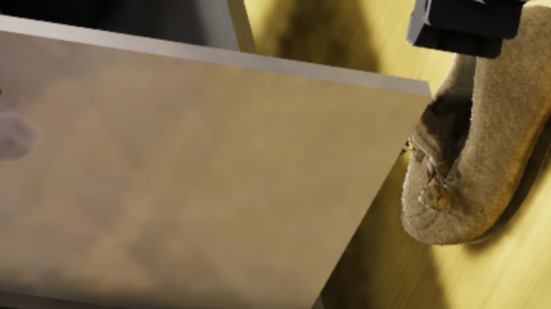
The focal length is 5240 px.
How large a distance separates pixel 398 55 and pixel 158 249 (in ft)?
1.279

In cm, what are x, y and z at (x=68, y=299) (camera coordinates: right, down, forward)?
(-14.7, 10.3, 371.9)

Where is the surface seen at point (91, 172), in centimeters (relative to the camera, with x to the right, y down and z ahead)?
(-12.7, 1.2, 362.5)

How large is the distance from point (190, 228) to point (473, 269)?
25.9 cm

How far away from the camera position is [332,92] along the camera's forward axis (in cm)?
360.8

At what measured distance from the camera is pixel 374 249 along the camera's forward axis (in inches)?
157.87

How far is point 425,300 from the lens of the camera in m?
3.911

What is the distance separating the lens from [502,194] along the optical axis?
147.93 inches

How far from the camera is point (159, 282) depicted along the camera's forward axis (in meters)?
3.724

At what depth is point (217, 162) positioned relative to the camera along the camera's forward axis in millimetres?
3640

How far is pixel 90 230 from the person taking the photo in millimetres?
3669

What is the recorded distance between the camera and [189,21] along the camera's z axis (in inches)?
160.44

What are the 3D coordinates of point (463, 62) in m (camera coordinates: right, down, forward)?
(0.134, -0.066, 3.742)

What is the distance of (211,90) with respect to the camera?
3.585 metres

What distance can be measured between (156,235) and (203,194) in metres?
0.050
